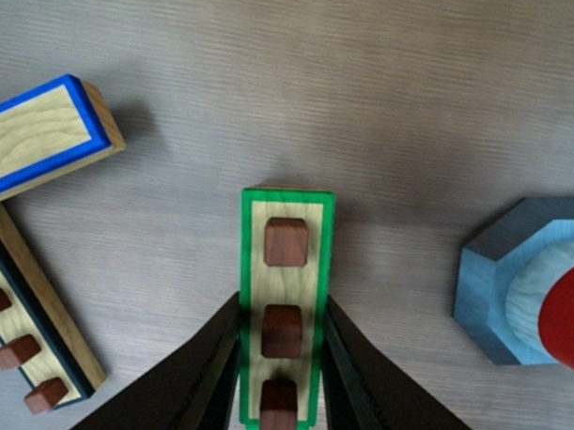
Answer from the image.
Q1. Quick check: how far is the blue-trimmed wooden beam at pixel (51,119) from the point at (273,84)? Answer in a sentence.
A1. That's roughly 0.103 m.

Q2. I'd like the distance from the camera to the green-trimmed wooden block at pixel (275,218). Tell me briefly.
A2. Roughly 0.073 m from the viewpoint.

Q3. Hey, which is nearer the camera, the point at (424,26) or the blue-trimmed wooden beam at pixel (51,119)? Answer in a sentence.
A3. The blue-trimmed wooden beam at pixel (51,119) is the nearer one.

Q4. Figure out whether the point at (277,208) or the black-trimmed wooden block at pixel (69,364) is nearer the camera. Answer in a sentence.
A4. It's the point at (277,208).

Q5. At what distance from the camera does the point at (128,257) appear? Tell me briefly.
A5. Depth: 0.143 m.

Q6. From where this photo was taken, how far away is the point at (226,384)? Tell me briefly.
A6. Roughly 0.075 m from the viewpoint.

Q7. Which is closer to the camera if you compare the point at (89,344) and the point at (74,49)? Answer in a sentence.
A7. That would be the point at (74,49).

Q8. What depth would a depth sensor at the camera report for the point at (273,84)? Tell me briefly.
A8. 0.124 m.

